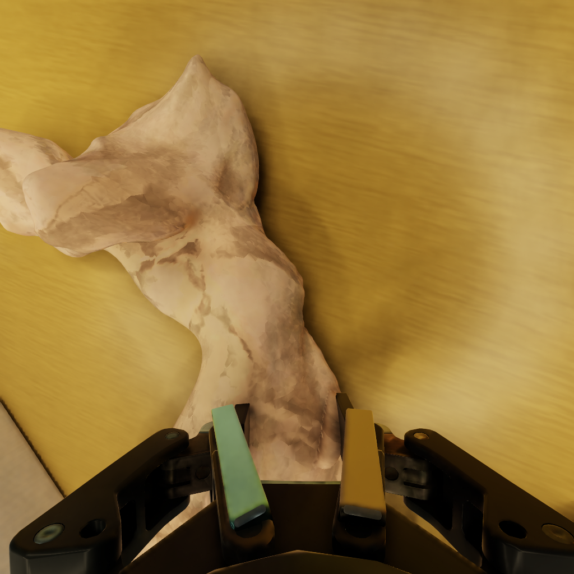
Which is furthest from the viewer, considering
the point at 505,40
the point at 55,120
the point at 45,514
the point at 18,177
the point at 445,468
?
the point at 55,120

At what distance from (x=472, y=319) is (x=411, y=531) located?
0.393ft

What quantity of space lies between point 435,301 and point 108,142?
7.26 inches

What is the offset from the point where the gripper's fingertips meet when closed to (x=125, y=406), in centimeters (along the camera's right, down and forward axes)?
(-12.1, 2.1, 6.2)

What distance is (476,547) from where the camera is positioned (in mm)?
97

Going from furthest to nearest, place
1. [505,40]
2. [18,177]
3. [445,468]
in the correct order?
1. [18,177]
2. [505,40]
3. [445,468]

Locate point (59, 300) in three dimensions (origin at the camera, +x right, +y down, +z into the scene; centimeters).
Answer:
(-16.7, 1.0, 24.1)

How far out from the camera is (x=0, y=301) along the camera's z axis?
257 mm

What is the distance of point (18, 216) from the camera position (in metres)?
0.180

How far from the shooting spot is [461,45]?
15.8cm

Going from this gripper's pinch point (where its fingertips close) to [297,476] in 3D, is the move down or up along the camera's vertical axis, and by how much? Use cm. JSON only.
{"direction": "down", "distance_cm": 2.3}

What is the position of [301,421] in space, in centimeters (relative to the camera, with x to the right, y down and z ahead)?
(0.7, 6.6, 16.2)

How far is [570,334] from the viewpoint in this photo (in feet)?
0.529

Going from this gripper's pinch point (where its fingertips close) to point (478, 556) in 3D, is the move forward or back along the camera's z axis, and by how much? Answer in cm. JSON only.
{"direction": "back", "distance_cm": 8.1}

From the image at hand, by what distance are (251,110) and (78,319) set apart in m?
0.188

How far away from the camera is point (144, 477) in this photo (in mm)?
105

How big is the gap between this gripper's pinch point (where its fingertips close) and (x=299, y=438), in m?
0.019

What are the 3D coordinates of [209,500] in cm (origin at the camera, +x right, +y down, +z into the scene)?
(-3.6, 9.9, 15.3)

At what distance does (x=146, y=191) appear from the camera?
0.151m

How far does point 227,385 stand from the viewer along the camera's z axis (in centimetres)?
15.9

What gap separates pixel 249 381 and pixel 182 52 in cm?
19.1

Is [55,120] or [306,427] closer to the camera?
[306,427]

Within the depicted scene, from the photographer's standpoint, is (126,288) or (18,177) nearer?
(18,177)

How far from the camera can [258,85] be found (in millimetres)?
184

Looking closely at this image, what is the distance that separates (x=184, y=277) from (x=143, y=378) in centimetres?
9.9

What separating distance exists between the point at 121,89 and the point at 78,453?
0.264 m

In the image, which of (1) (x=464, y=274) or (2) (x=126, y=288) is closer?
(1) (x=464, y=274)
